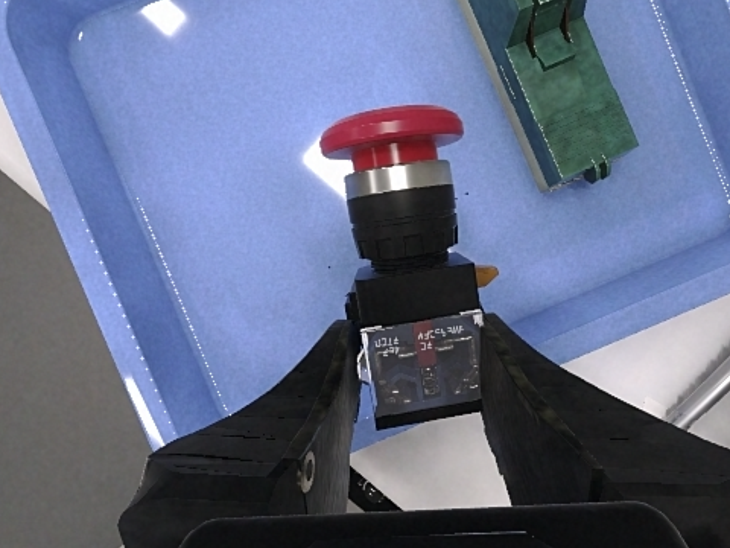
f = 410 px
farther object (point 505,306 | point 584,105) - point 505,306
range to point 397,137 - 9 centimetres
point 622,226 to point 204,381 dist - 23 centimetres
depth at point 467,209 - 20 centimetres
